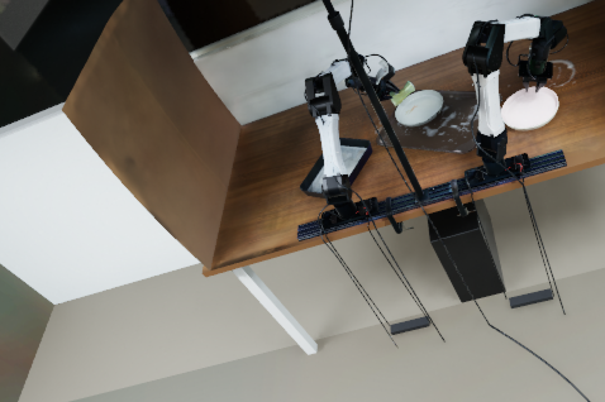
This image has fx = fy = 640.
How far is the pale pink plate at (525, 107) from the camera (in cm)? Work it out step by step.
Actual size ~ 17.8 cm
Edge pixels: (502, 107), (556, 107)
Apparent size = 556 - 502 = 54 px
Depth = focal length * actual size / apparent size = 640 * 17.8 / 54 = 211.0 cm
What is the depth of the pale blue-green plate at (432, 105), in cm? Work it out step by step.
Actual size ~ 18.6 cm
Edge pixels: (396, 119), (441, 97)
Apparent size = sqrt((441 - 396)**2 + (119 - 97)**2) = 50 px
Depth = focal length * actual size / apparent size = 640 * 18.6 / 50 = 238.1 cm
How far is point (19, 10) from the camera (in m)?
2.467
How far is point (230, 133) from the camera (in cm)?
271.8
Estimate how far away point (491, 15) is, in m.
2.435
